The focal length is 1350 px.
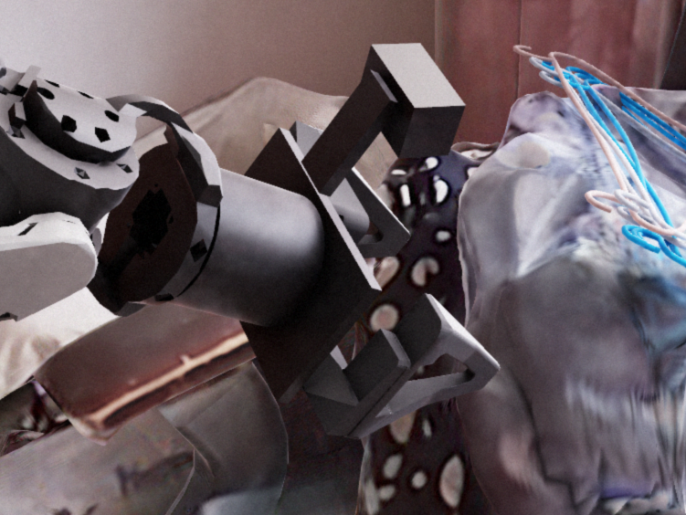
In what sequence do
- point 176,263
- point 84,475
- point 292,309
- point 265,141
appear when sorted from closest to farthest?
point 176,263 < point 292,309 < point 84,475 < point 265,141

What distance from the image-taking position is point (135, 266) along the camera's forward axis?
0.52 meters

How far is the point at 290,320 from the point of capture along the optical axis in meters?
0.55

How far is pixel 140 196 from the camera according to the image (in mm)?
527

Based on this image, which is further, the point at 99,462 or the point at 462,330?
the point at 99,462

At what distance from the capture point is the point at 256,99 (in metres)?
1.55

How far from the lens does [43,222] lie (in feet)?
1.47

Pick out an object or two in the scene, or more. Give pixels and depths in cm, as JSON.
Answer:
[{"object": "plastic clothes hanger", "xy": [521, 50], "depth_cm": 122.6}]

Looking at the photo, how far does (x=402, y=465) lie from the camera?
109.9cm

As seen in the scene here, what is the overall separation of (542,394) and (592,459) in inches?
2.38

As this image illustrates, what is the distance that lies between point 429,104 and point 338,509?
0.78 metres

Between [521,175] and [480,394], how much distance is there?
170mm

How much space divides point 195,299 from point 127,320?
0.61 metres

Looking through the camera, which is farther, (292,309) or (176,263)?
(292,309)

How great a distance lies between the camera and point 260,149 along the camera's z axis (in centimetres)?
158.1

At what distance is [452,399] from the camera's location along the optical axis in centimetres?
107.0

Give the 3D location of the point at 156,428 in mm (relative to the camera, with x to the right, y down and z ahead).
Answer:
(-174, 160, 1258)

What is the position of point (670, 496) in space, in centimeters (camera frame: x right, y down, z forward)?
(24.3, 17.8, 99.9)
